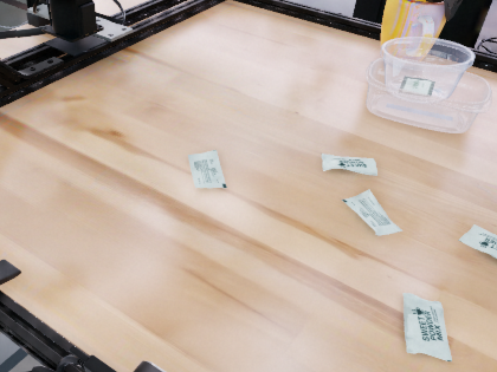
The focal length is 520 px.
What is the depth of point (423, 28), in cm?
71.3
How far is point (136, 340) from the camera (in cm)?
40.0
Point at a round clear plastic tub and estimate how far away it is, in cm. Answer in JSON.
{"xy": [410, 59], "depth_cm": 68.9}
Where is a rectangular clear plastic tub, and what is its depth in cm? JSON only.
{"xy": [471, 104], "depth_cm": 61.0}
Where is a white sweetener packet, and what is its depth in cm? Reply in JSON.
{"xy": [206, 171], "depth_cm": 56.4}
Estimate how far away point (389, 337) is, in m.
0.411
